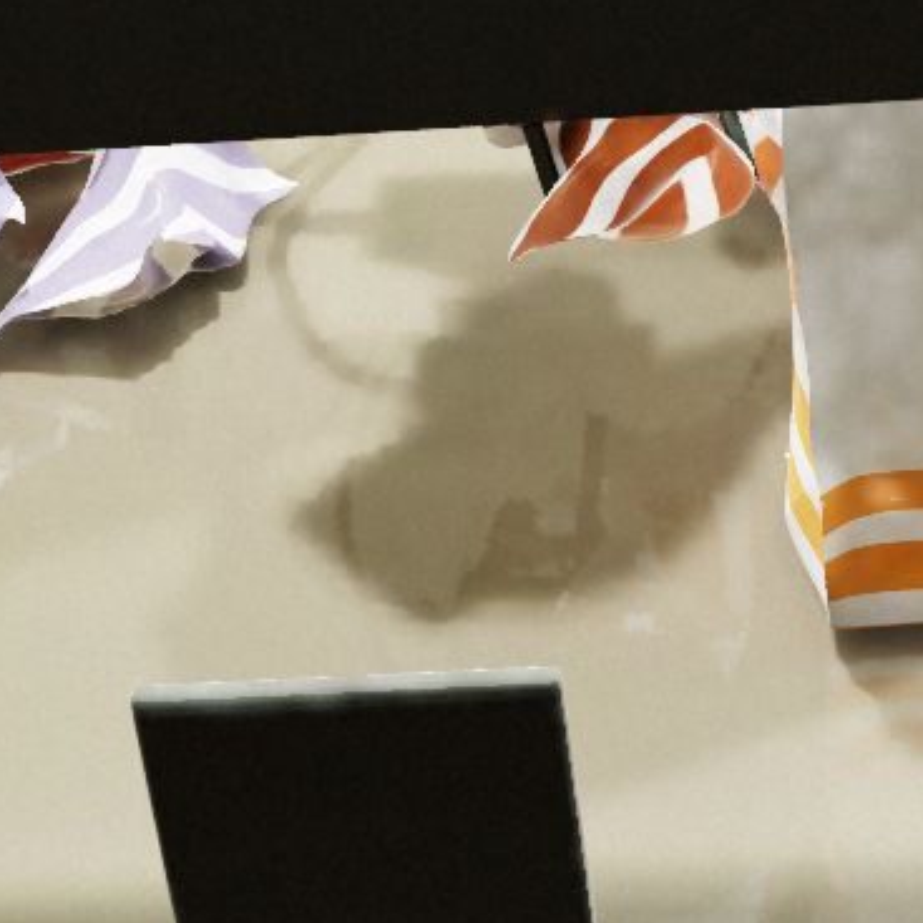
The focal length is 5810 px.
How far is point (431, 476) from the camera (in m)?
1.808
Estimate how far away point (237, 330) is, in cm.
187.1
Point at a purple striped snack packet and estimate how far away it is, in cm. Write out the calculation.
Pixel: (172, 230)
Opposite edges: (89, 176), (141, 301)
Size in pixels = √((141 − 89)² + (301 − 176)²) = 135 px
True size ≈ 4.4 cm
Distance = focal length × true size ÷ size in pixels = 5810 × 4.4 ÷ 135 = 189.4 cm
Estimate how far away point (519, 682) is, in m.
1.361
